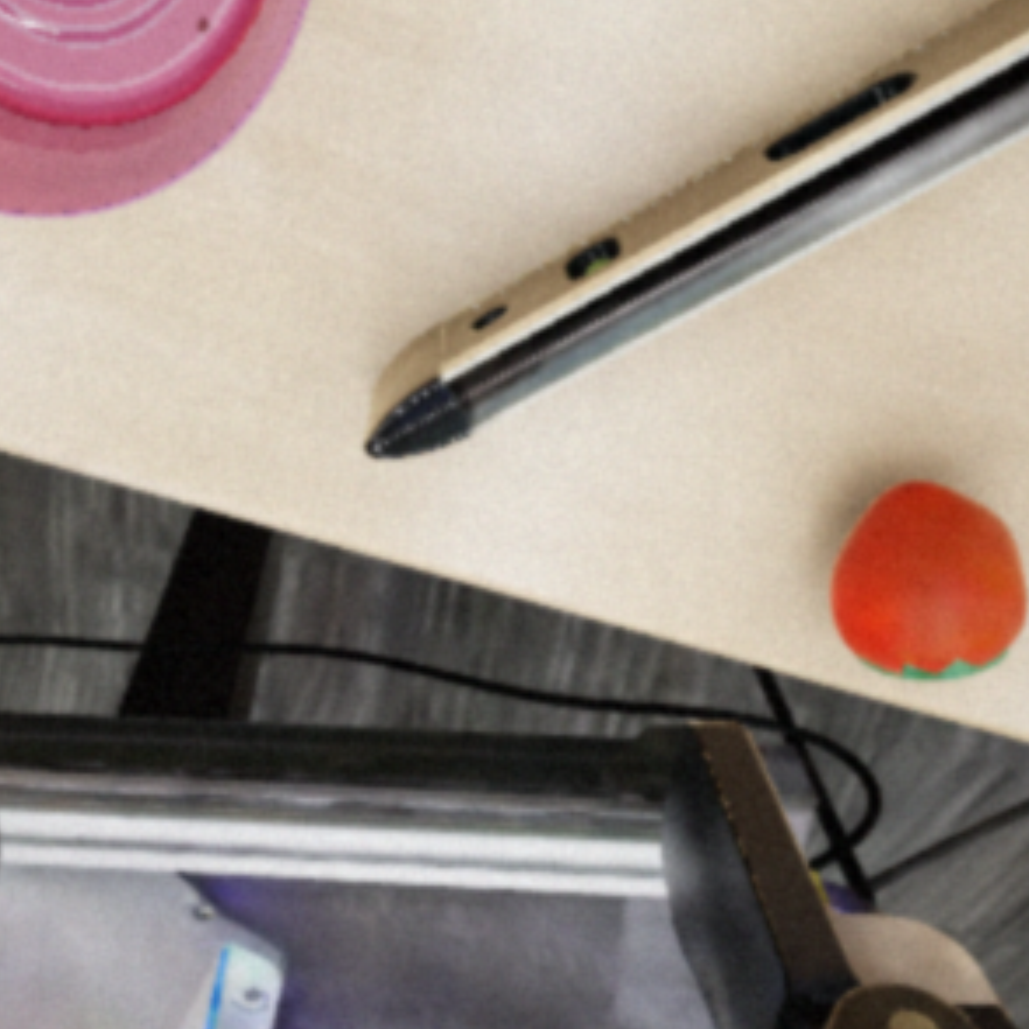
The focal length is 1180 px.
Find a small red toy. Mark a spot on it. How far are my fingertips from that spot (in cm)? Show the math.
Where the fingertips would meet: pixel (331, 728), depth ≈ 14.6 cm
Small red toy: pixel (929, 568), depth ≈ 27.3 cm
Ahead = object depth − fingertip depth = 27.3 − 14.6 = 12.7 cm
Right of the fingertips ≈ 13.8 cm
Down from the fingertips ≈ -2.4 cm
Straight-line distance = √(ahead² + right² + down²) = √(12.7² + 13.8² + (-2.4)²) = 18.9 cm
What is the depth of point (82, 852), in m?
0.432
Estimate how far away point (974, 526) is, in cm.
27.6
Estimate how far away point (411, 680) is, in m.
1.490
